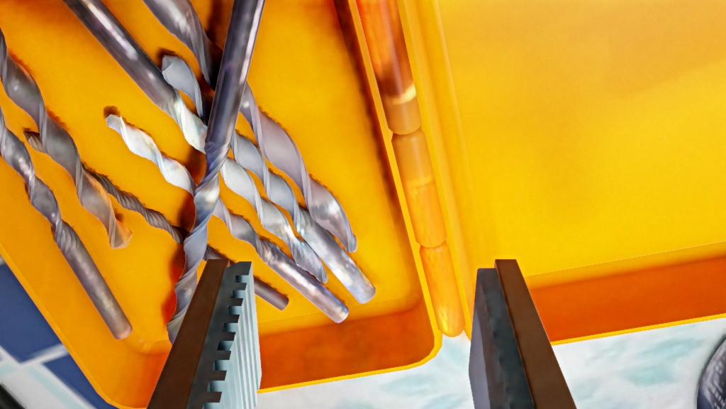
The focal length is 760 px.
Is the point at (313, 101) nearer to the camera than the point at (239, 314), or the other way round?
point at (239, 314)

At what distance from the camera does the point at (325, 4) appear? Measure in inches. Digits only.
6.9

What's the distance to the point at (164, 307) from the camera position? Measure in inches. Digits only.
9.2

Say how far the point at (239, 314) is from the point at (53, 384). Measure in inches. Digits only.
7.0

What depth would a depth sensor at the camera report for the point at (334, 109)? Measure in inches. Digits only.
7.6

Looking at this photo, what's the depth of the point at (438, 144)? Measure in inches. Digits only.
7.2

